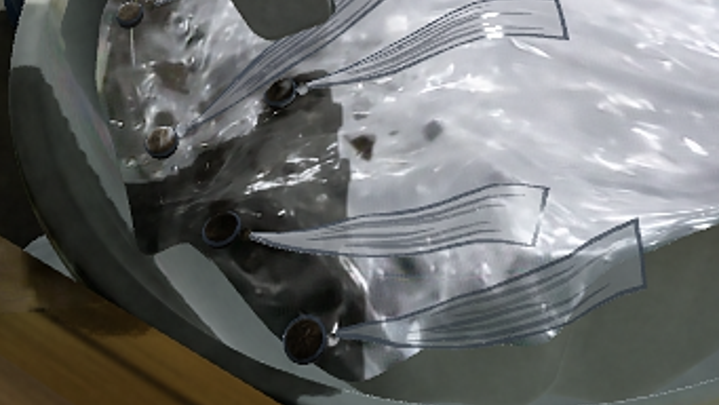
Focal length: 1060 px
Is the spot at (405, 15) more in the foreground than the spot at (656, 197)? Return a boolean. -> false
Which of the spot at (327, 144) and the translucent striped strip at (517, 309) is at the front, depth-wise? Answer in a sentence. -> The translucent striped strip at (517, 309) is closer to the camera.
Can you tell how far the spot at (523, 370) is from the camera? Tell me briefly. -> 549 mm from the camera.
